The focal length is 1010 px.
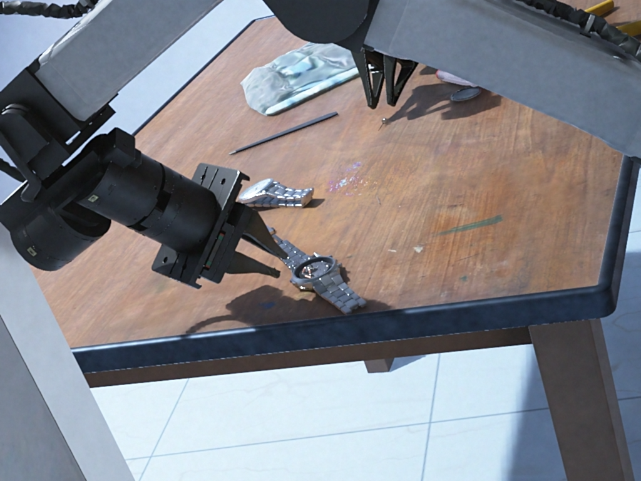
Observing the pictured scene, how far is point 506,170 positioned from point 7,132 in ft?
1.616

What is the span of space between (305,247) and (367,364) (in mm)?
1194

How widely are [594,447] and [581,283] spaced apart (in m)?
0.172

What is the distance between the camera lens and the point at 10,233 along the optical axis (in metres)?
0.807

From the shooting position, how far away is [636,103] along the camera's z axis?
61.7 centimetres

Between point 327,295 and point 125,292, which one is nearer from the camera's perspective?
point 327,295

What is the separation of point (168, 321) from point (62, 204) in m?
0.203

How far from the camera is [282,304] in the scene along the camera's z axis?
35.31 inches

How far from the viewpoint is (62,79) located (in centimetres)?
70.9

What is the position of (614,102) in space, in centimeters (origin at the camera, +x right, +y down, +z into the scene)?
(18.1, -8.5, 62.2)

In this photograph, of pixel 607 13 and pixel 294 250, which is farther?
pixel 607 13

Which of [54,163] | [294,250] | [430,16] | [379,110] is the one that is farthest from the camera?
[379,110]

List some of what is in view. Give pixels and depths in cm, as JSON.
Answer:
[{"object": "teal patterned cloth", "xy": [261, 94], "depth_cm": 142.5}, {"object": "silver wristwatch", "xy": [297, 261], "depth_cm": 95.1}]

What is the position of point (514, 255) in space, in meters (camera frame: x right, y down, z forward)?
(0.163, 0.013, 0.850)

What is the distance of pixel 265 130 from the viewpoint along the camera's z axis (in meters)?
1.323

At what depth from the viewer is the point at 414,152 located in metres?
1.108

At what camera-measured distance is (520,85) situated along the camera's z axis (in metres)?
0.635

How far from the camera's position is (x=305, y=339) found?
85.7 cm
